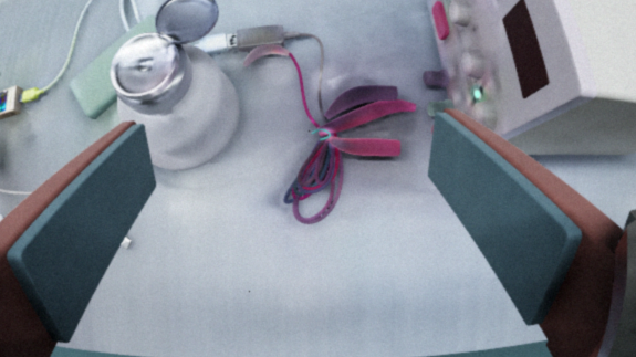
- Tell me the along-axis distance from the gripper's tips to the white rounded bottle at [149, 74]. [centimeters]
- 9.6 centimeters in the pointing direction.
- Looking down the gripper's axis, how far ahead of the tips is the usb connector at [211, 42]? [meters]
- 0.198 meters along the approach axis.
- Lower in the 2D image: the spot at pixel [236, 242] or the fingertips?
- In the 2D image, the spot at pixel [236, 242] appears lower than the fingertips.
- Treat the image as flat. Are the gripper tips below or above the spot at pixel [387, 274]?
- The gripper tips appear above the spot at pixel [387, 274] in the image.
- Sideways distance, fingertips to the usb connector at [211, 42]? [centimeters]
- Roughly 6.0 centimeters left.
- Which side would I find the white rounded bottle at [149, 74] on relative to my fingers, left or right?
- left
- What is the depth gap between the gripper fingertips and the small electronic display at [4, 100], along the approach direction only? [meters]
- About 0.188 meters along the axis.
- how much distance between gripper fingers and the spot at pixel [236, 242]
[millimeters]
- Roughly 173 millimeters.
